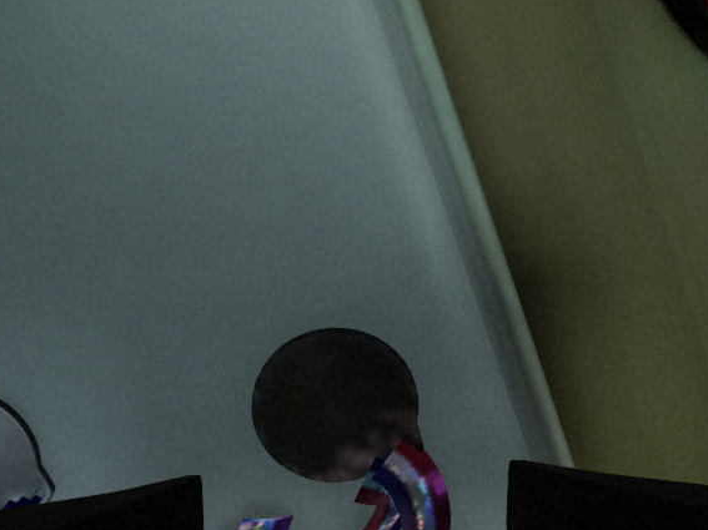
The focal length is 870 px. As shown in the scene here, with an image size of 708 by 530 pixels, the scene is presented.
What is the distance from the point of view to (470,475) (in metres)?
0.215

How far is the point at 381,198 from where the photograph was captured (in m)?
0.201

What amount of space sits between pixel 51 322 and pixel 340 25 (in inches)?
3.80

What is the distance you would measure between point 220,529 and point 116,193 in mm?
87

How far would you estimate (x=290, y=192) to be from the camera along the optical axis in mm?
200

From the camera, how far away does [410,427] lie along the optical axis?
20.8 cm

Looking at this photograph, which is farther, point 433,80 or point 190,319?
point 190,319

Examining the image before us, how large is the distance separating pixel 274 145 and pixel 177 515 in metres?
0.091

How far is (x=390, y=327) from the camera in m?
0.207

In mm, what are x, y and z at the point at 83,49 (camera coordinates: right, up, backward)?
(-60, 48, -193)

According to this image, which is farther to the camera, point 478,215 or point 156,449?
point 156,449

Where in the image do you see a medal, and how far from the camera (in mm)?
[305, 424], 206 mm

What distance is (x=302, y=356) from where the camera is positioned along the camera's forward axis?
20.1 cm

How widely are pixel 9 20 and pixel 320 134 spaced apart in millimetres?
73

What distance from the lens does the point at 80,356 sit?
0.682 feet

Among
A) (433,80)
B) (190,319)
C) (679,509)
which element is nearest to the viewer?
(679,509)

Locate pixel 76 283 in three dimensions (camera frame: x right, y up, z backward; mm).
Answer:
(-65, -4, -204)

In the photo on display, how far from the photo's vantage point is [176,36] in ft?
0.633
